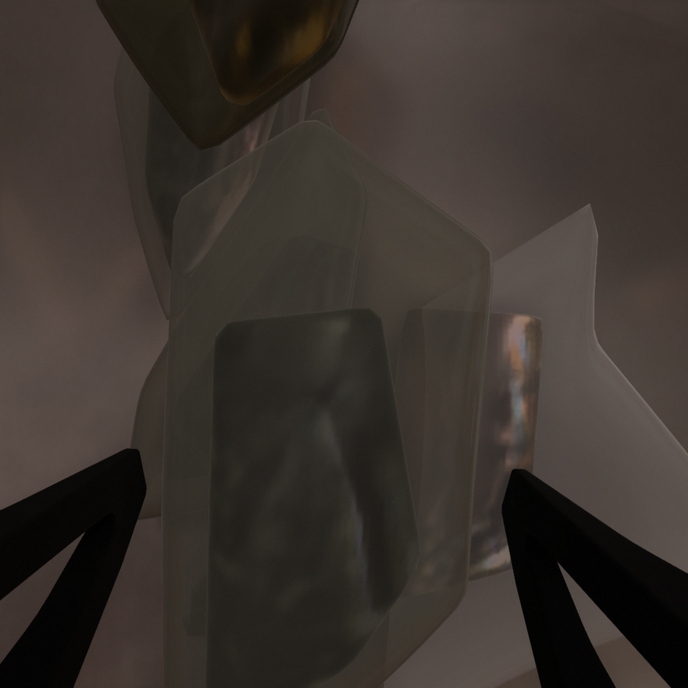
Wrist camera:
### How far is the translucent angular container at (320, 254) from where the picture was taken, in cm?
10.4 centimeters

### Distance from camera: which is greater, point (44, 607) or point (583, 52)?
Point (583, 52)

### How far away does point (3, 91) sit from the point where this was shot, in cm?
16.2 centimeters

